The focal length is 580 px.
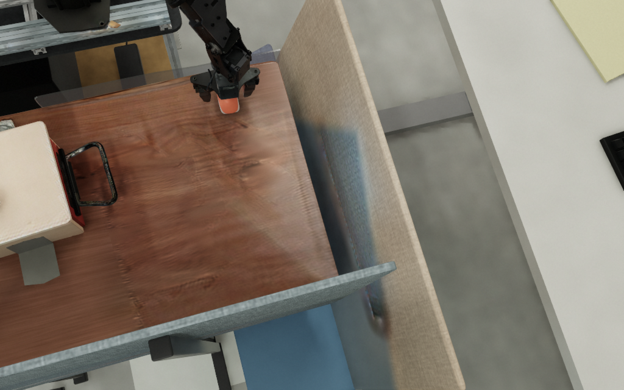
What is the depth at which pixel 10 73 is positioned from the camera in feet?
3.794

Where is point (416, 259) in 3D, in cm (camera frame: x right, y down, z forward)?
(14.1, 8.7, 77.4)

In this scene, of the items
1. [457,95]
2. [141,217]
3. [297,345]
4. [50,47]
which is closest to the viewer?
[141,217]

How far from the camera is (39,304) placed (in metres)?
0.844

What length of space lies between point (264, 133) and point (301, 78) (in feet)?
0.462

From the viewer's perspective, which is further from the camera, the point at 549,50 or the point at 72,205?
the point at 549,50

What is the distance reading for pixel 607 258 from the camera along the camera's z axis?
35.83 inches

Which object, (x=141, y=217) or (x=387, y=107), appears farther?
(x=387, y=107)

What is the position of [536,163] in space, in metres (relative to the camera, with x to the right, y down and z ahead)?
(0.367, -0.051, 0.939)

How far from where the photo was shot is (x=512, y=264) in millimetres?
1657

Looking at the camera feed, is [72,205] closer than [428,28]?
Yes

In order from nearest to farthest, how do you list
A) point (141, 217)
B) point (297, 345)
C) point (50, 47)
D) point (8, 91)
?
point (141, 217)
point (50, 47)
point (297, 345)
point (8, 91)

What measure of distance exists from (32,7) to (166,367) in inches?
36.53

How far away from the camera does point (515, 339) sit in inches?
63.07

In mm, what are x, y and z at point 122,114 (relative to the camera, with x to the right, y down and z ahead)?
(-307, -130, 931)

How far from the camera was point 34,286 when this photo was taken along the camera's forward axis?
849 mm

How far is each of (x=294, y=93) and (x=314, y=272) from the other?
0.353 metres

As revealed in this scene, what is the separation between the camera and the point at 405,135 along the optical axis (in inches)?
67.92

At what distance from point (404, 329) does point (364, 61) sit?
3.670 feet

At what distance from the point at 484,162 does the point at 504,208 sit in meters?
0.149

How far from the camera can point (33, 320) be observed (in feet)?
2.748

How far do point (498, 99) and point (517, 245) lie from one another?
82.5 cm

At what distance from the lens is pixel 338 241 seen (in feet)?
3.279
